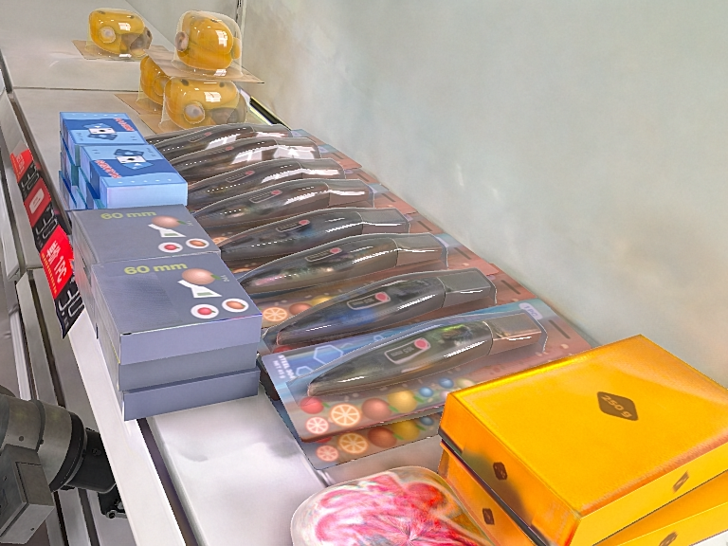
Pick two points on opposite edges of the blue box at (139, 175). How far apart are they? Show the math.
Real size ≈ 7.5 cm
Edges: (86, 177), (180, 175)
Size in pixels = √((180 − 86)² + (177 − 175)²) = 94 px
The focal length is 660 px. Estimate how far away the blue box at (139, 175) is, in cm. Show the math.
Depth = focal length × real size ÷ size in pixels = 660 × 7.5 ÷ 94 = 52.7 cm
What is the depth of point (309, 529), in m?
0.305
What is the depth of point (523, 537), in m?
0.304
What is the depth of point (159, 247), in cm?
43.6
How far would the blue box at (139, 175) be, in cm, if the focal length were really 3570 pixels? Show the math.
Depth = focal length × real size ÷ size in pixels = 3570 × 7.5 ÷ 94 = 284.8 cm
